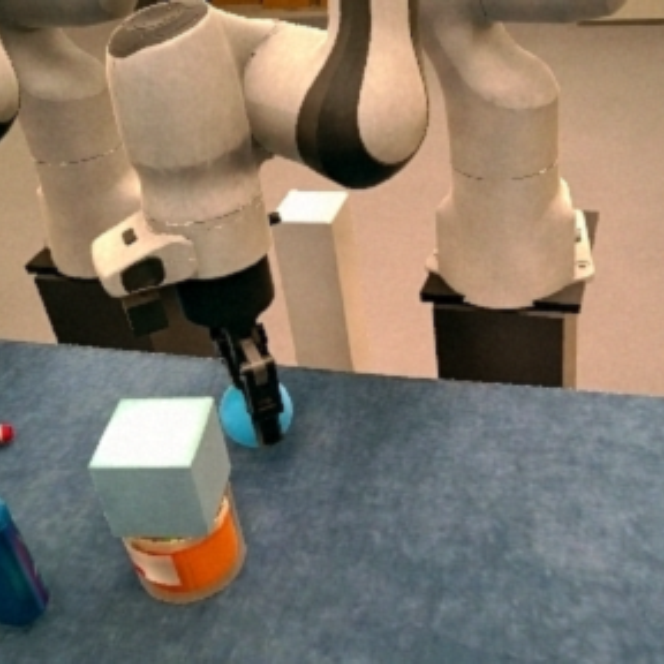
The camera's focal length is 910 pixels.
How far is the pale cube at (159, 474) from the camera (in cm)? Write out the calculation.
True size ≈ 9.7 cm
Edges: (159, 399), (159, 537)
Size in the image = 537 - 399 = 138 px
Depth = focal length * true size / size in the image = 910 * 9.7 / 138 = 64.0 cm
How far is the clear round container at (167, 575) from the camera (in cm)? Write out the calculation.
True size ≈ 8.1 cm
Edges: (138, 578), (245, 546)
Size in the image = sqrt((245 - 138)^2 + (578 - 546)^2) = 112 px
Depth = focal length * true size / size in the image = 910 * 8.1 / 112 = 65.8 cm
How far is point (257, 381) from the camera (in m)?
0.689
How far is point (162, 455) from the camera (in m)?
0.615
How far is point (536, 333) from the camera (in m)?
0.960
